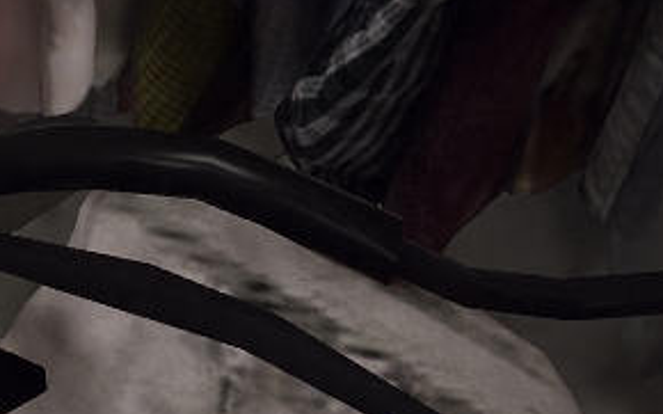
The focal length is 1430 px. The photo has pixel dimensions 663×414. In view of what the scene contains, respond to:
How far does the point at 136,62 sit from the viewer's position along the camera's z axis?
0.488 metres

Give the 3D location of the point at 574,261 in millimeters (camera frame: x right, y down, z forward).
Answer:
(103, 23, 617)

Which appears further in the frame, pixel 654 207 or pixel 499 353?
pixel 499 353

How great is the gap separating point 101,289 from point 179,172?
22 millimetres

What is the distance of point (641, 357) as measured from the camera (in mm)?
524

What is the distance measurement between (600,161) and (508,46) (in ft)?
0.339

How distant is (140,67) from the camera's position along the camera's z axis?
1.593 ft

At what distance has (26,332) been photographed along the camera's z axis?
1.615ft

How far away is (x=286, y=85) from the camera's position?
0.493 m

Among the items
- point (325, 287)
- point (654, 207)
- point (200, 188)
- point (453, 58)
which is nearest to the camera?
point (200, 188)

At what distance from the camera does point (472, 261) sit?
60.7cm

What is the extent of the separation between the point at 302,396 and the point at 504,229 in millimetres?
167

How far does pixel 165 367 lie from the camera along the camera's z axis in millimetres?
490

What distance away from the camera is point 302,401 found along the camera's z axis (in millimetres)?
485

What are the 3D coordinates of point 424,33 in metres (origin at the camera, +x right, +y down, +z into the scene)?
(0.025, -0.048, 0.401)

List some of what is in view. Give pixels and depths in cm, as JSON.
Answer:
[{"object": "dark red shirt", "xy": [456, 179], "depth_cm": 46.7}]

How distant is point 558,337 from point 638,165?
0.423ft

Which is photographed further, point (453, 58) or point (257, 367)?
point (257, 367)
